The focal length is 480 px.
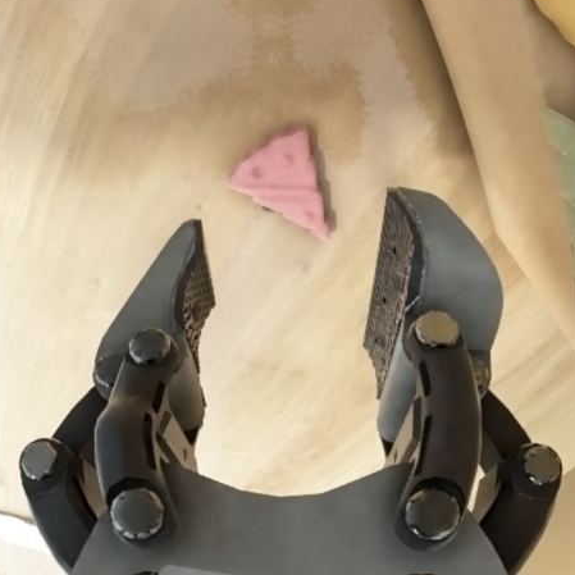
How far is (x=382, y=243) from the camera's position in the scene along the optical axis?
0.353 ft

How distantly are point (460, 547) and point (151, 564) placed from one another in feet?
0.152

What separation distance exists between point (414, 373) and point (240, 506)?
39 mm

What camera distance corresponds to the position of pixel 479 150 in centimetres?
16.9

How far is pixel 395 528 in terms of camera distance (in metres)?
0.064

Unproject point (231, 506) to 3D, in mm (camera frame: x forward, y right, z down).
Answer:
(69, -9, 34)

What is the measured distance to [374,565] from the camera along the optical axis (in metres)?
0.062

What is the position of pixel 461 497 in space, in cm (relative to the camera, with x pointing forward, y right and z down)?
(6.2, 2.5, 3.1)

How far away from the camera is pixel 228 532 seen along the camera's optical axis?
6.6cm

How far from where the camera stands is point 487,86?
12.3 centimetres

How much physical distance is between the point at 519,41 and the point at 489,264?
5.0 centimetres

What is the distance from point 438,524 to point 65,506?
0.061 m

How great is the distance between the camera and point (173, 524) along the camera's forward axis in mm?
64

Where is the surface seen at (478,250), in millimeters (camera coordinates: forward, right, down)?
(87, 37, -7)

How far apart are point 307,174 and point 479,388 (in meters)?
0.116

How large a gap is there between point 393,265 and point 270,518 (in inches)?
2.40

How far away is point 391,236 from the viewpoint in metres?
0.103

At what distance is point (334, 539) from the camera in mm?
65
